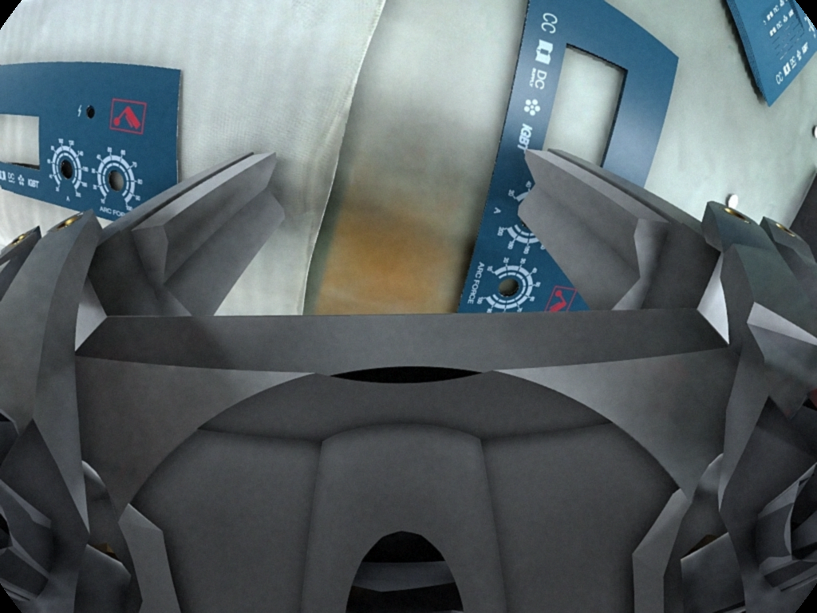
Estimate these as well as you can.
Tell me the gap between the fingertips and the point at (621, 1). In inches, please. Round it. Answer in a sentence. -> I estimate 4 inches.
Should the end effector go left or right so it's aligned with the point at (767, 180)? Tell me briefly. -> Should be right.
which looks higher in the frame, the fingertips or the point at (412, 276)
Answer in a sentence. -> The fingertips are higher in the frame.
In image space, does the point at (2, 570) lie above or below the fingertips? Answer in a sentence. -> The point at (2, 570) appears below the fingertips in the frame.
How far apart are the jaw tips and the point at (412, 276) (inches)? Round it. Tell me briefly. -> Around 2 inches to the point at (412, 276).
